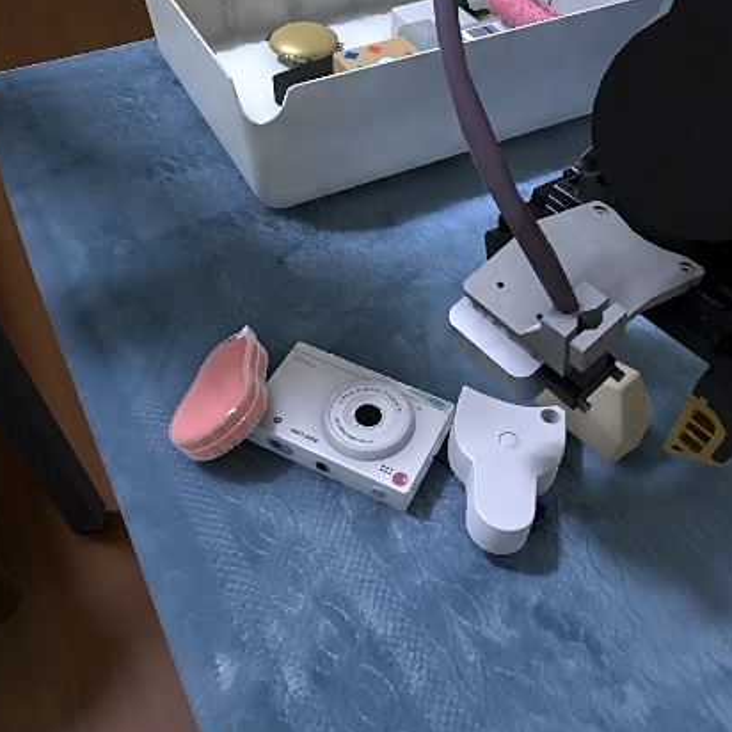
1. Could you estimate how far the spot at pixel 315,146 is from the camera, in millimeters?
445 mm
2. What's the distance from my viewpoint to the gold round compact mirror at 286,36, in millimeters?
586 mm
3. closer to camera: the spot at pixel 47,477 or the spot at pixel 477,317?
the spot at pixel 477,317
4. The spot at pixel 427,139 is how far from the camera, in millimeters?
485 mm
5. Using depth, how far is the gold round compact mirror at 286,36 from the spot at pixel 315,146, in millimeters?
195 mm
